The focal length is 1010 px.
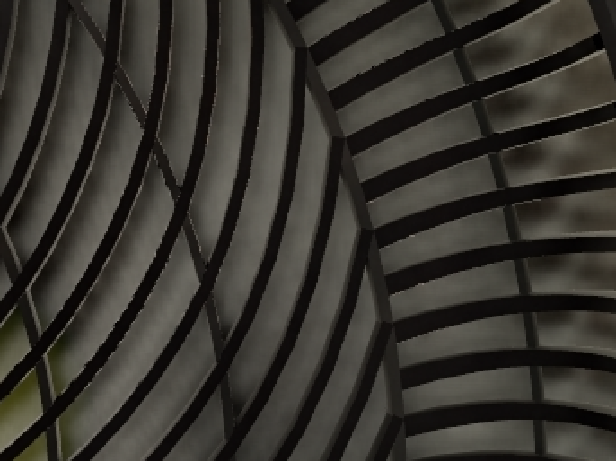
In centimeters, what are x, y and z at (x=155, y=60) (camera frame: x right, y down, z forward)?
(-2.9, -3.3, 19.6)

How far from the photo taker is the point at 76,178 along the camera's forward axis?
0.629 ft

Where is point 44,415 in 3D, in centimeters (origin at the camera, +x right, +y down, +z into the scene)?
(-5.0, 3.5, 19.1)

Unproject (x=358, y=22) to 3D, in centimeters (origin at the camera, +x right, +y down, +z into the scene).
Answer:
(1.0, -4.1, 19.9)

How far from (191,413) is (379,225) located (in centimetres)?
5.2

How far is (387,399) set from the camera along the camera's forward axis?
0.669ft

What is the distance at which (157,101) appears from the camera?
194 millimetres

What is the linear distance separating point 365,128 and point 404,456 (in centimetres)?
6.6

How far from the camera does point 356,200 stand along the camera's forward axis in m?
0.199

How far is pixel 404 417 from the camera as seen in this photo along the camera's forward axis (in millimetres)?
202

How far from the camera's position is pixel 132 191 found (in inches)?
7.60

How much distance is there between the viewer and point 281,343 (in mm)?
198

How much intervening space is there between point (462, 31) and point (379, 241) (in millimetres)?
44

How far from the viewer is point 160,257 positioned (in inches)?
7.63

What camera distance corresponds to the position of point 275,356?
0.197 meters
